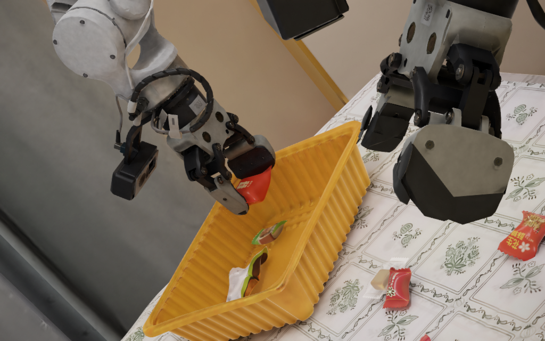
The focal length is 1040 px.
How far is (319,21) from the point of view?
53.2cm

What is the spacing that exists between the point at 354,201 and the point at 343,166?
5.7 centimetres

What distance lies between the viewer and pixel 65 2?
112.3 centimetres

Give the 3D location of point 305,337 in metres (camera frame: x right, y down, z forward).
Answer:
(0.032, 0.162, 1.005)

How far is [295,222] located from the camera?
47.73 inches

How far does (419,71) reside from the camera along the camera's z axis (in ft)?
1.87

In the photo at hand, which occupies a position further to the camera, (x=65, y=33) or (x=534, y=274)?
(x=65, y=33)

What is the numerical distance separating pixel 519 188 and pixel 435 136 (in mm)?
444

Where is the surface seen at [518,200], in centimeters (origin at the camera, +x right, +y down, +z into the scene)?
(22.4, 2.7, 94.3)

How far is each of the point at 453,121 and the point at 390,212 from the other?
54.6cm

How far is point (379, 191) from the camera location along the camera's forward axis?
1140mm

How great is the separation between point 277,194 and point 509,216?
1.247ft

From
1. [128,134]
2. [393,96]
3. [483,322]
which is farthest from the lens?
[128,134]

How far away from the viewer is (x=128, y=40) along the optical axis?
1.06 meters

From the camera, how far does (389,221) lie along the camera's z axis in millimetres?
1072

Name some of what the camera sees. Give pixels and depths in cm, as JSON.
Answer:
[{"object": "green wrapped brown candy", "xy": [267, 235], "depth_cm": 120.5}, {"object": "red snack pack", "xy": [257, 193], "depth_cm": 115.1}, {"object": "silver snack pouch", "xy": [247, 277], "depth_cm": 112.9}, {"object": "red wrapped candy", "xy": [520, 238], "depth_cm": 86.4}]

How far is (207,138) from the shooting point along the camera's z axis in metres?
1.12

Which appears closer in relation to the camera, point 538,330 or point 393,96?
point 393,96
